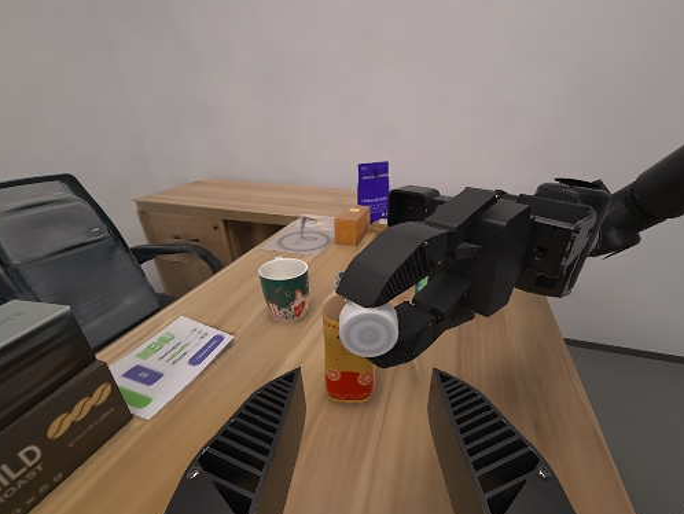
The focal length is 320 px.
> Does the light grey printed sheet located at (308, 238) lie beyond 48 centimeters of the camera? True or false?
true
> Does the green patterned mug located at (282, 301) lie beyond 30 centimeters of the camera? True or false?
true
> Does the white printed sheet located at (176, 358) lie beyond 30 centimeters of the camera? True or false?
true
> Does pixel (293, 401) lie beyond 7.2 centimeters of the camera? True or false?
true
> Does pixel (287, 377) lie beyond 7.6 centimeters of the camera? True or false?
true
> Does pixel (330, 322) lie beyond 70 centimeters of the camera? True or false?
false
